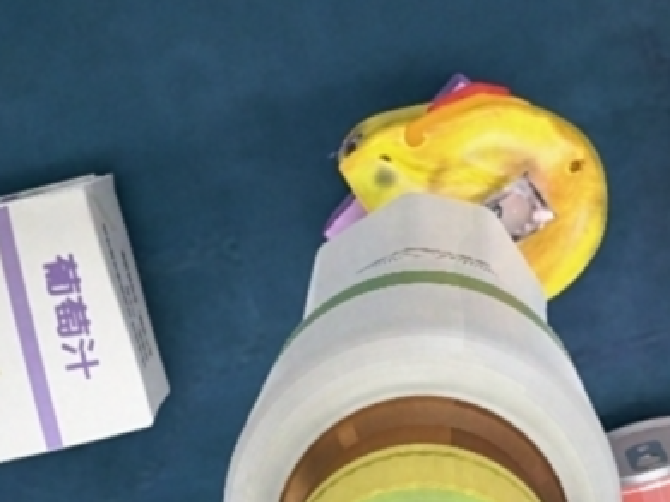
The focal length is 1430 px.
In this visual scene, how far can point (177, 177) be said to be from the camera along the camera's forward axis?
0.523 metres

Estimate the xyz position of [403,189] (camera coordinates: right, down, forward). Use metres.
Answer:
(0.021, -0.019, 0.432)

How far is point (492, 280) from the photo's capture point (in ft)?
0.932

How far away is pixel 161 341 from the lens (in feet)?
1.751

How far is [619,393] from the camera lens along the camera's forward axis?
524 millimetres

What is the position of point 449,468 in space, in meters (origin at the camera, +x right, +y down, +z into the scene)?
(0.015, 0.028, 0.188)

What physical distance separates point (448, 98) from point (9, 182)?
0.178m

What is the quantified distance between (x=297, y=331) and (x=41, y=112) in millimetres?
283

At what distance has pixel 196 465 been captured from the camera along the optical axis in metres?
0.541

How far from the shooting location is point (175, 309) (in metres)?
0.531

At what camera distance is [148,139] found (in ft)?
1.709

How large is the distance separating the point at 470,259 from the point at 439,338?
0.311ft

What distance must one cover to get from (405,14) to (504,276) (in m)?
0.210

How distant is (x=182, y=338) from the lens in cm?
53.3

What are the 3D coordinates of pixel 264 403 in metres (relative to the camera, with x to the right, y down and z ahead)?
(-0.011, 0.023, 0.224)

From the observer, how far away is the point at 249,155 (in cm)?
51.9

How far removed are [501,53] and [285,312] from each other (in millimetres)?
123
